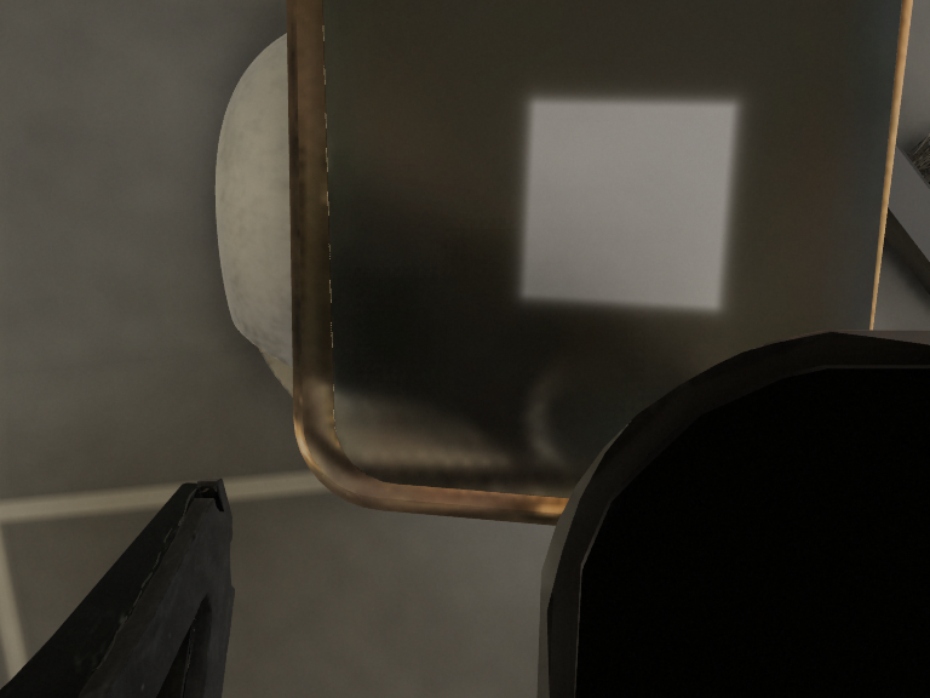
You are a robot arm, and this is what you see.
> Determine whether point (928, 196) or point (878, 194) is closer to the gripper's fingertip. Reply in plain English.
Of point (928, 196) and point (878, 194), the manipulator's fingertips sit nearer to point (878, 194).
> Gripper needs to go left or right to reach point (227, 257)? Reply in plain English.
Relative to the end effector, point (227, 257) falls on the left.
> Along the gripper's forward direction, how far do the fingertips have left to point (227, 257)? Reply in plain English.
The along-axis distance from the fingertips to point (227, 257) works out to 1.8 inches.
